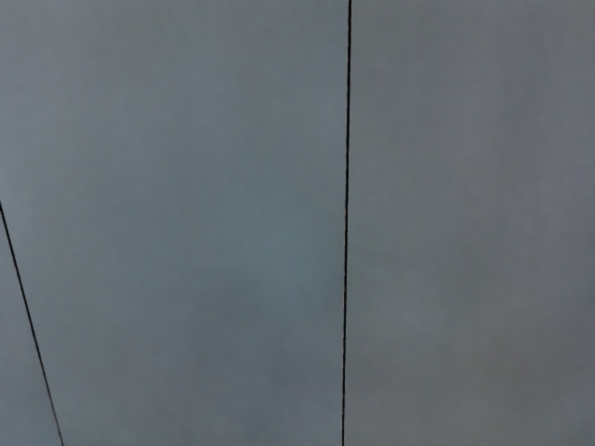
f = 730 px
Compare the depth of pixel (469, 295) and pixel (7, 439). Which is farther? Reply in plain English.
Between pixel (469, 295) and pixel (7, 439), the one lying at greater depth is pixel (7, 439).
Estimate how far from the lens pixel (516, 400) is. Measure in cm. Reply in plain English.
Pixel (516, 400) sits 97.1 cm from the camera.
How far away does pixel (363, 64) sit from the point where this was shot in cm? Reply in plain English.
Pixel (363, 64) has a depth from the camera of 74.6 cm.
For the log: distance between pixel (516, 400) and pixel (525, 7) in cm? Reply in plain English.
Going straight from pixel (516, 400) to pixel (525, 7) covers 51.8 cm.
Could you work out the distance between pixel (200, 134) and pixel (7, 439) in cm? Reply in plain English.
A string stretched from pixel (200, 134) to pixel (7, 439) would measure 57.9 cm.
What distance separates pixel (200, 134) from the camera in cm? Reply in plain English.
From where the picture was taken, pixel (200, 134) is about 79.6 cm away.
